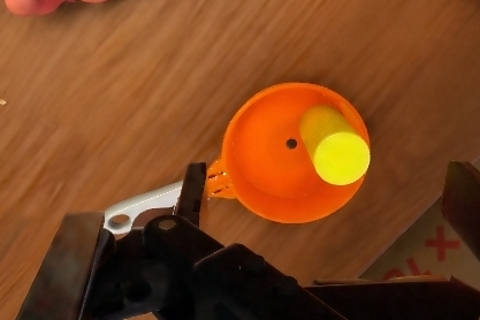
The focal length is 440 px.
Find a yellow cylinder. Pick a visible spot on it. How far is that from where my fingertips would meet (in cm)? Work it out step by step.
Where the fingertips would meet: pixel (321, 167), depth ~ 17.1 cm
Yellow cylinder: pixel (327, 130), depth ~ 23.2 cm
Ahead = object depth - fingertip depth = 23.2 - 17.1 = 6.1 cm
Right of the fingertips ~ 1.3 cm
Down from the fingertips ~ -1.4 cm
Total distance = sqrt(ahead**2 + right**2 + down**2) = sqrt(6.1**2 + 1.3**2 + (-1.4)**2) = 6.4 cm
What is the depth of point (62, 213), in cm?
30.5
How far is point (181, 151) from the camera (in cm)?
29.4
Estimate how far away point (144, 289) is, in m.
0.10
